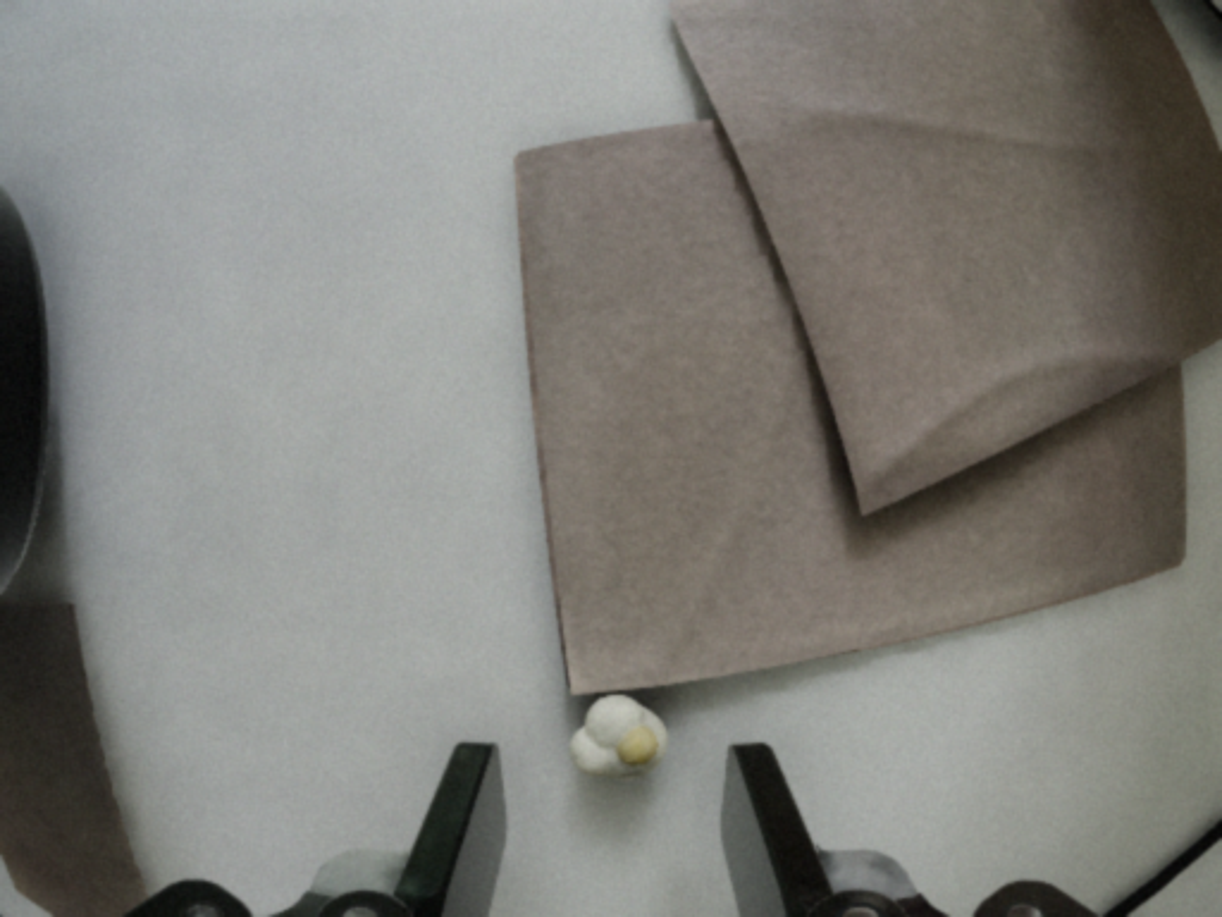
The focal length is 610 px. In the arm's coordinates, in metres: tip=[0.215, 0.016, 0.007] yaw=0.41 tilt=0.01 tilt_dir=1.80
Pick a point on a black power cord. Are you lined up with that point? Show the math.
Black power cord: at (1134, 896)
Going straight down, the gripper lands at: (611, 761)
Gap right in the image ≈ 0.203 m
Gap up in the image ≈ -0.114 m
Image right, in the arm's axes = (cos(yaw), sin(yaw)) = (cos(0.41), sin(0.41)) = (0.917, 0.399)
Image up, in the arm's axes = (-sin(yaw), cos(yaw)) = (-0.399, 0.917)
Move = gap right * image right + gap up * image up = 0.203 * (0.917, 0.399) + (-0.114) * (-0.399, 0.917) = (0.232, -0.024) m
New position = tip + move = (0.215, 0.016) + (0.232, -0.024) = (0.447, -0.008) m
Length of the move = sqrt(0.232^2 + (-0.024)^2) = 0.233 m
Lined up (within 0.02 m)? 0.233 >= 0.02, so no
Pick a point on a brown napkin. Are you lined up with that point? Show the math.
Brown napkin: at (712, 524)
Going straight down, the gripper lands at: (611, 761)
Gap right in the image ≈ 0.018 m
Gap up in the image ≈ 0.044 m
Image right, in the arm's axes = (cos(yaw), sin(yaw)) = (cos(0.41), sin(0.41)) = (0.917, 0.399)
Image up, in the arm's axes = (-sin(yaw), cos(yaw)) = (-0.399, 0.917)
Move = gap right * image right + gap up * image up = 0.018 * (0.917, 0.399) + 0.044 * (-0.399, 0.917) = (-0.001, 0.048) m
New position = tip + move = (0.215, 0.016) + (-0.001, 0.048) = (0.214, 0.064) m
Length of the move = sqrt((-0.001)^2 + 0.048^2) = 0.048 m
Lined up (within 0.02 m)? 0.048 >= 0.02, so no
